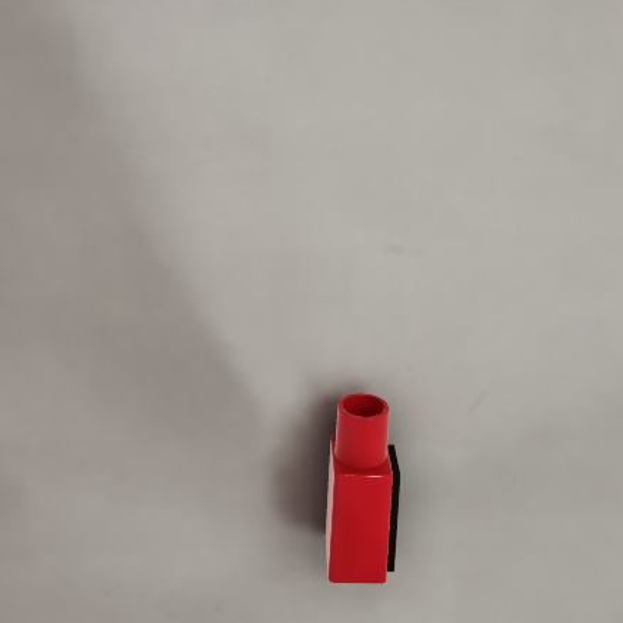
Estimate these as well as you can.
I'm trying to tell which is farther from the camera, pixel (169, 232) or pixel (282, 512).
pixel (282, 512)

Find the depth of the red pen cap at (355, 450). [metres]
0.156

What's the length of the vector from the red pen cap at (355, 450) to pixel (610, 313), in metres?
0.053

